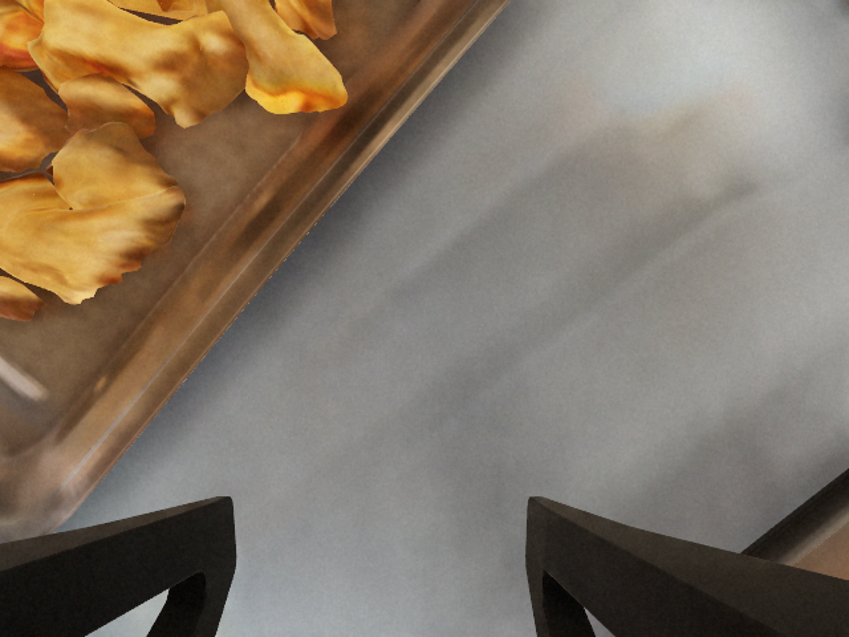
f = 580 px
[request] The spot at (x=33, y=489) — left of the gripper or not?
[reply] yes
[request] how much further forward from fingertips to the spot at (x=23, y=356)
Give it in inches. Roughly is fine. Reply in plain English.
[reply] The approach-axis offset between the TCP and the spot at (x=23, y=356) is 3in.
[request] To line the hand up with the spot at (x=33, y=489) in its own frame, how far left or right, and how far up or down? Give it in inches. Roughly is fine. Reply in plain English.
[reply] Aligning the claw with the spot at (x=33, y=489) in the gripper's own frame takes 4in left and 1in down.
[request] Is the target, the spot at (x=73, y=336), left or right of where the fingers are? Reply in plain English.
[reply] The lateral correction needed for the spot at (x=73, y=336) is to the left.
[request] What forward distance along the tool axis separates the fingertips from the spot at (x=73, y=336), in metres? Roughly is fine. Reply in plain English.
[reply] Along the gripper's pointing direction, the spot at (x=73, y=336) lies ahead of the fingertips by 0.09m.
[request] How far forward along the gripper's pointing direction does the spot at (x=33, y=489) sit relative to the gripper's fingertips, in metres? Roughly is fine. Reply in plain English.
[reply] The spot at (x=33, y=489) lies ahead of the gripper tips, along the gripper axis, by 0.06m.
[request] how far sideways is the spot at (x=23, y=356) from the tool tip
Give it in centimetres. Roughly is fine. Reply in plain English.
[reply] The side offset from the fingertips to the spot at (x=23, y=356) works out to 12cm left.
